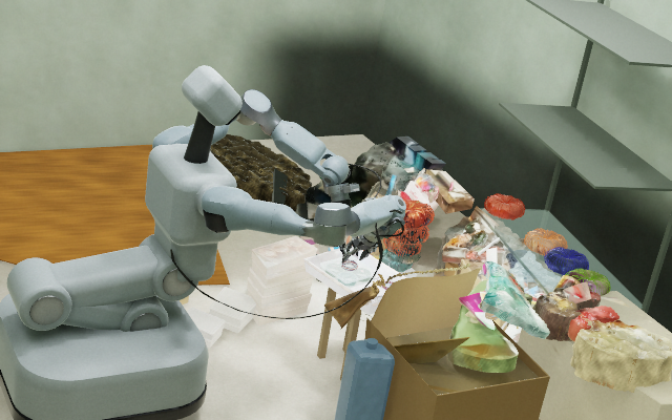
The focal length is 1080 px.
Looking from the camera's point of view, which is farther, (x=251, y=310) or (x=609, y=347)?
(x=251, y=310)

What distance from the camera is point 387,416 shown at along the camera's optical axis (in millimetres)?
3411

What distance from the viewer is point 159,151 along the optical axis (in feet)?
10.872

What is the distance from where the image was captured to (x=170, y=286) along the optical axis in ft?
10.929

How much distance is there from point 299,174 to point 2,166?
1.354m

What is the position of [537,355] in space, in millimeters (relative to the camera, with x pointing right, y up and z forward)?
(681, -493, 3658)

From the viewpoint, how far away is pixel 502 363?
3.335 meters

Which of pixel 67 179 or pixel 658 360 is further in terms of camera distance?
pixel 67 179

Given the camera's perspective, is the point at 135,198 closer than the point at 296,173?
Yes

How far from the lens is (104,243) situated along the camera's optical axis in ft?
14.333

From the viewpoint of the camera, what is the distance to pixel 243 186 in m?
4.977

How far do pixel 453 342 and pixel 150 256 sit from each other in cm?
97.8

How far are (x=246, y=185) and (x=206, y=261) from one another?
164.4 cm

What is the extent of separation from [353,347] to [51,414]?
3.006 feet

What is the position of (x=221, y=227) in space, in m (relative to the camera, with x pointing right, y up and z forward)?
(-0.333, -0.050, 3.129)

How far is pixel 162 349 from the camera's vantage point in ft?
10.779

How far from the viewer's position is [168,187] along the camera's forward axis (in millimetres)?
3207
